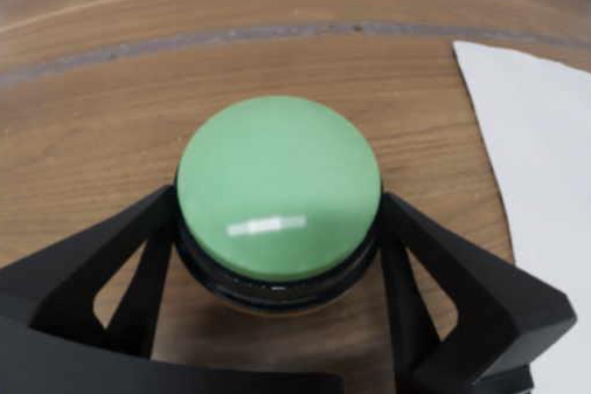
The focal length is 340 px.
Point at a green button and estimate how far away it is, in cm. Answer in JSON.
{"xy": [271, 220], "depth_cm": 9.6}
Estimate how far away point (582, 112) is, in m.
0.21
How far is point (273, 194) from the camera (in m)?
0.10
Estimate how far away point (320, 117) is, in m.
0.12
